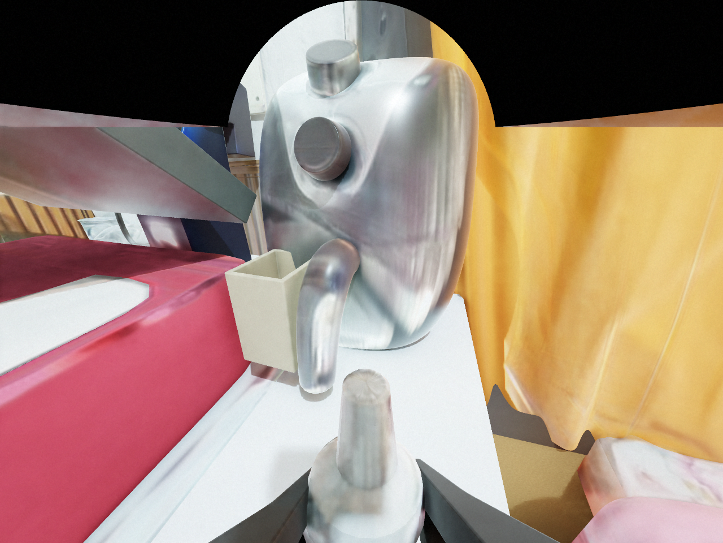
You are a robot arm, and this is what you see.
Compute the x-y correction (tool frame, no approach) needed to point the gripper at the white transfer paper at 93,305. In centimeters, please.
left 22.5 centimeters, then up 5.6 centimeters
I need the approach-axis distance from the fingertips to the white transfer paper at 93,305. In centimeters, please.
~11.0 centimeters
